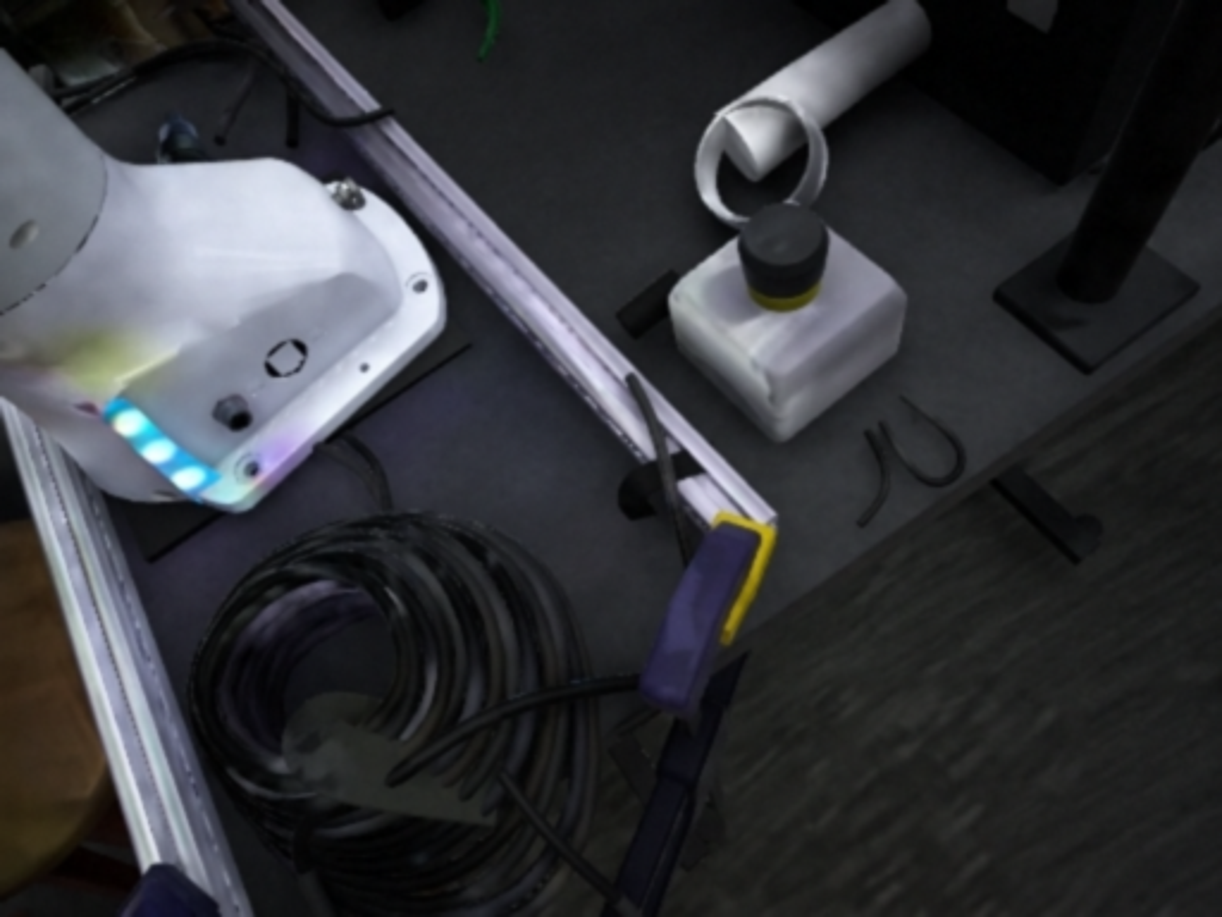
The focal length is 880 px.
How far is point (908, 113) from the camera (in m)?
0.49
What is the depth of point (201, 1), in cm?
165.2
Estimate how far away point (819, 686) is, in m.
1.30
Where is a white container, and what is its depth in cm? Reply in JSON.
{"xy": [750, 325], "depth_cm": 38.8}
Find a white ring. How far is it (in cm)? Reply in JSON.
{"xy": [767, 113], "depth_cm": 45.3}
